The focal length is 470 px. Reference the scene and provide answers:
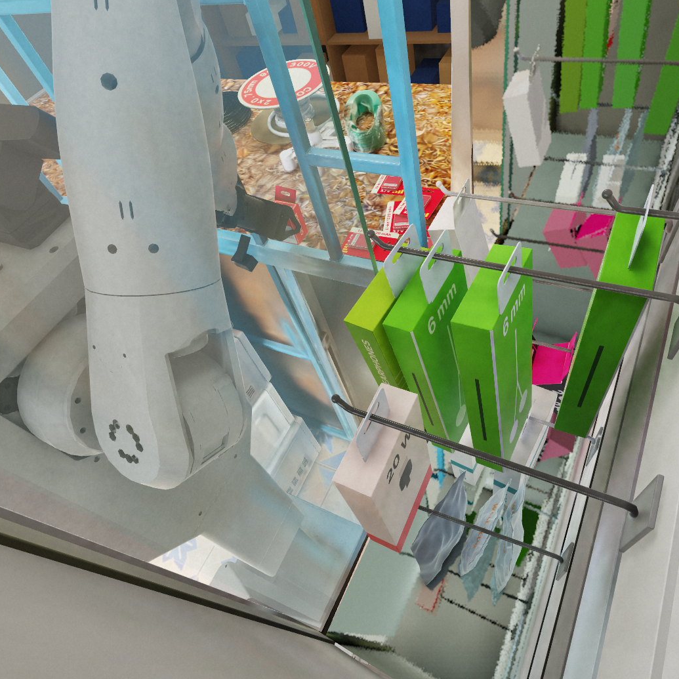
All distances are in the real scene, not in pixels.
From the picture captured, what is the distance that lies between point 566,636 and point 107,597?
0.325 metres

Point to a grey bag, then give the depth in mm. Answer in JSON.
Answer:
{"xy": [440, 530], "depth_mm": 540}

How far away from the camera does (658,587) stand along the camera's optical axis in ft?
0.632

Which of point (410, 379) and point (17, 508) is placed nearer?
point (410, 379)

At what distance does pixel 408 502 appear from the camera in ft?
1.317

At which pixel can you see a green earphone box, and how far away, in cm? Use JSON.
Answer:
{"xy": [494, 321], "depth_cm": 29.7}

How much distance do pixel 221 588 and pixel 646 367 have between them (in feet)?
4.539

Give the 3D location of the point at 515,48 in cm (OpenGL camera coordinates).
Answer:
(17.7, 29.1, -47.0)

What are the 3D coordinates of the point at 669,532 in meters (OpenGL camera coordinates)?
(0.144, -0.084, -0.201)

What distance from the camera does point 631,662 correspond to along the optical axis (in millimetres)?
196

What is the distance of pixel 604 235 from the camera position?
1.934ft

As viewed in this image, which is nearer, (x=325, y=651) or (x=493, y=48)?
(x=493, y=48)

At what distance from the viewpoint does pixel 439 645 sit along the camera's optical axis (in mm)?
577

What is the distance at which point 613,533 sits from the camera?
0.307m

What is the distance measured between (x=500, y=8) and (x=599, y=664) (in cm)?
52.8

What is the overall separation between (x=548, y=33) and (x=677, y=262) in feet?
0.815

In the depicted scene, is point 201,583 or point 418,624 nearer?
point 201,583

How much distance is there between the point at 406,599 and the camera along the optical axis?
61.4cm

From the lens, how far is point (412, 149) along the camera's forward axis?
0.671m
